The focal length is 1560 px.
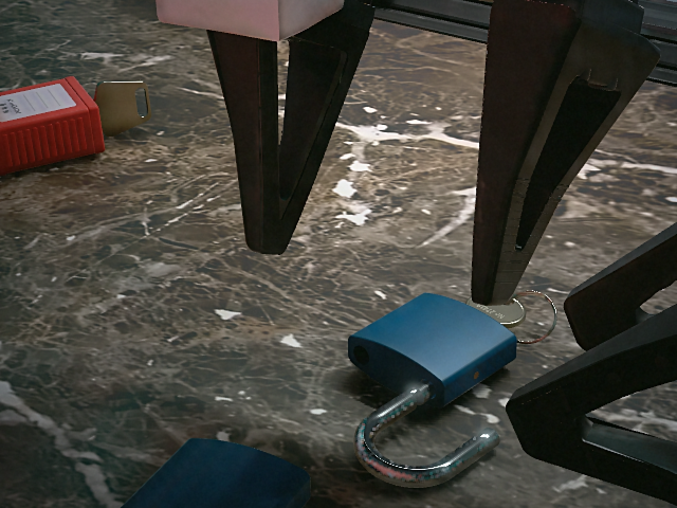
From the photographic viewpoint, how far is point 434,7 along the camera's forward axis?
0.763 meters

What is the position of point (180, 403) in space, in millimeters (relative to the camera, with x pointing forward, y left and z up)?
(456, 46, -44)

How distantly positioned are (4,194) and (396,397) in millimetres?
218

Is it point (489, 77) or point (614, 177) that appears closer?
point (489, 77)

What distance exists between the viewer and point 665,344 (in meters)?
0.280

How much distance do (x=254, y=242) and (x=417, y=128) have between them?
0.753 feet

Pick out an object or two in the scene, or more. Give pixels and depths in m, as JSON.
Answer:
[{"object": "blue padlock", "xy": [408, 356], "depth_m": 0.446}, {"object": "red padlock", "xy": [47, 107], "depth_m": 0.608}]

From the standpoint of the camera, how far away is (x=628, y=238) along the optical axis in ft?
1.768

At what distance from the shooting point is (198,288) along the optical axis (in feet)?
1.701

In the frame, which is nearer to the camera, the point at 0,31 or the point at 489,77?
the point at 489,77

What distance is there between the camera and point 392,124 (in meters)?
0.636

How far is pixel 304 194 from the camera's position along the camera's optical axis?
16.80 inches

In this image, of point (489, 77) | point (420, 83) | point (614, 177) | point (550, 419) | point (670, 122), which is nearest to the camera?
point (550, 419)

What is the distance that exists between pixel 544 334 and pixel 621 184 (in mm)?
115

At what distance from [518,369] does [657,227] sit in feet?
0.355

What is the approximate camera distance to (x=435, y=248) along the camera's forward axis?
21.18 inches

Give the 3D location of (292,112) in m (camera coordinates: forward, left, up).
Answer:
(0.431, 0.013, 0.039)

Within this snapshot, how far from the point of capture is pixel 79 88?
2.043ft
